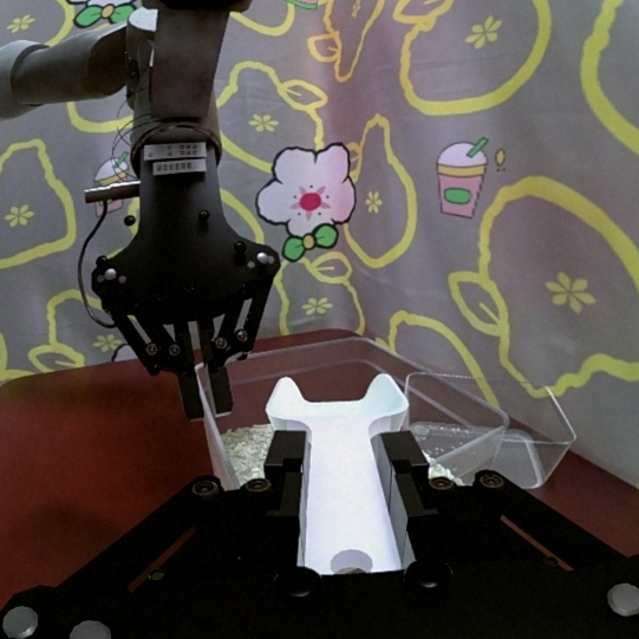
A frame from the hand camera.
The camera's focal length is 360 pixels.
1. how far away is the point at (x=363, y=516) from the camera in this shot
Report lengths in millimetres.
67
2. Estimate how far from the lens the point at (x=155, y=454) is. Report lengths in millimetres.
282
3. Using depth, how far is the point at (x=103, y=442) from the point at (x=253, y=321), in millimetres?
254
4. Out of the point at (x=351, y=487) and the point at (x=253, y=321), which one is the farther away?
point at (x=253, y=321)
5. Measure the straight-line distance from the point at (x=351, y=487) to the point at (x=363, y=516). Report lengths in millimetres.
11
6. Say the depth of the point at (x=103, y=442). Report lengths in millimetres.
290
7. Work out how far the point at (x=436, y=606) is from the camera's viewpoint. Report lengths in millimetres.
29
